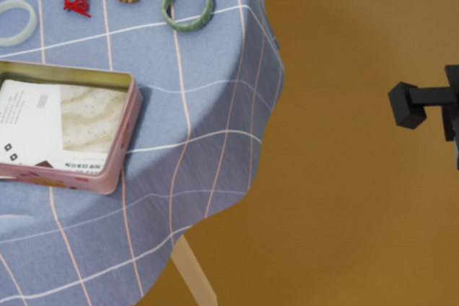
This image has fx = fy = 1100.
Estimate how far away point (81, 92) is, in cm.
144.5
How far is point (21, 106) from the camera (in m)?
1.451
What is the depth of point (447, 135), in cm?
126.1
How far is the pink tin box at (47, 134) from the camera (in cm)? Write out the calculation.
Physical size: about 16.3 cm
Edge pixels: (40, 185), (58, 65)
Apparent size = sqrt((58 - 40)^2 + (185 - 65)^2) = 121 px
Distance from the camera = focal length * physical size / apparent size = 1100 * 16.3 / 121 = 148.2 cm
